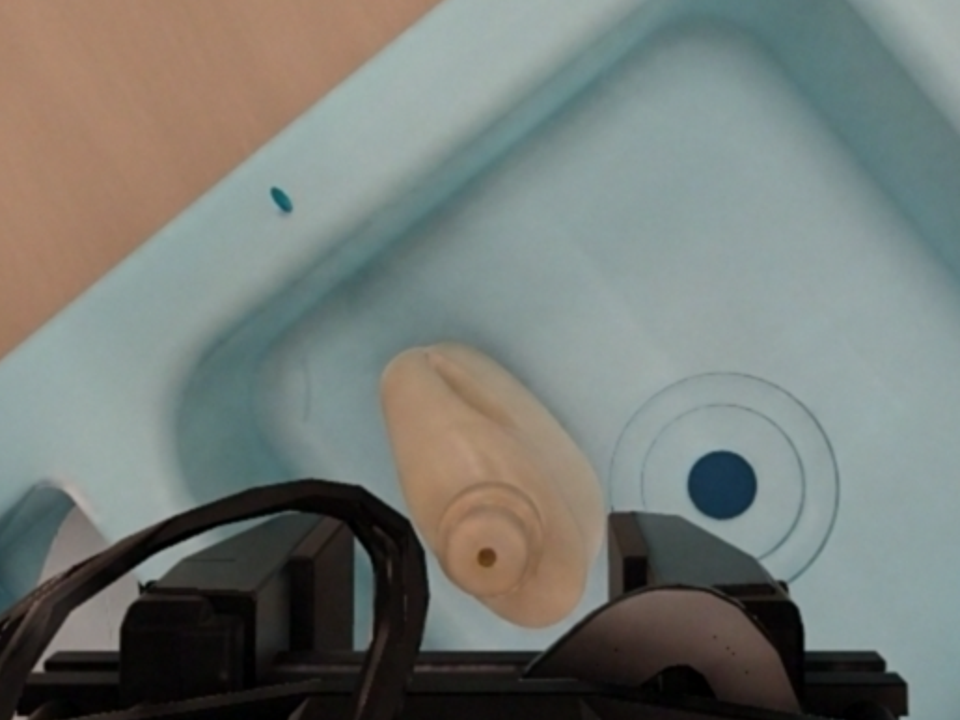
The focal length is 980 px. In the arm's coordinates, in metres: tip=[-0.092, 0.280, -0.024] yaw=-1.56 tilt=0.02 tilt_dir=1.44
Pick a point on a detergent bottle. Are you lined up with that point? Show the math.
Detergent bottle: at (452, 454)
Spot straight below the gripper: (480, 573)
Error right in the picture ~ -0.007 m
Error up in the picture ~ 0.016 m
Picture right, in the arm's axes = (cos(yaw), sin(yaw)) = (cos(-1.56), sin(-1.56)) = (0.011, -1.000)
Picture up, in the arm's axes = (-sin(yaw), cos(yaw)) = (1.000, 0.011)
Move = error right * picture right + error up * picture up = -0.007 * (0.011, -1.000) + 0.016 * (1.000, 0.011) = (0.016, 0.007) m
New position = tip + move = (-0.092, 0.280) + (0.016, 0.007) = (-0.076, 0.287) m
Length of the move = sqrt(0.016**2 + 0.007**2) = 0.017 m
Lined up (within 0.02 m)? 0.017 < 0.02, so yes
